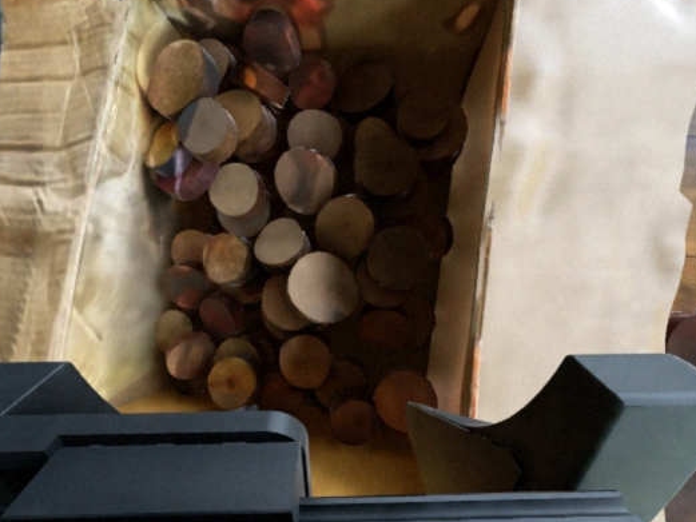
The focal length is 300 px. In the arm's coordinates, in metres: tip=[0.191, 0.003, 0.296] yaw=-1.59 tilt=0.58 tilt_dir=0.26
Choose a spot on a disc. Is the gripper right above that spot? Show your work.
Disc: at (314, 365)
Going straight down, the gripper lands at: (368, 347)
Offset right in the picture ≈ -0.045 m
Offset up in the picture ≈ -0.004 m
Picture right, in the arm's axes = (cos(yaw), sin(yaw)) = (cos(-1.59), sin(-1.59)) = (-0.019, -1.000)
Picture up, in the arm's axes = (-sin(yaw), cos(yaw)) = (1.000, -0.019)
Move = offset right × picture right + offset up × picture up = -0.045 × (-0.019, -1.000) + (-0.004) × (1.000, -0.019) = (-0.003, 0.045) m
New position = tip + move = (0.191, 0.003) + (-0.003, 0.045) = (0.188, 0.048) m
Length of the move = √((-0.003)² + 0.045²) = 0.045 m
Lined up (within 0.02 m)? 0.045 ≥ 0.02, so no
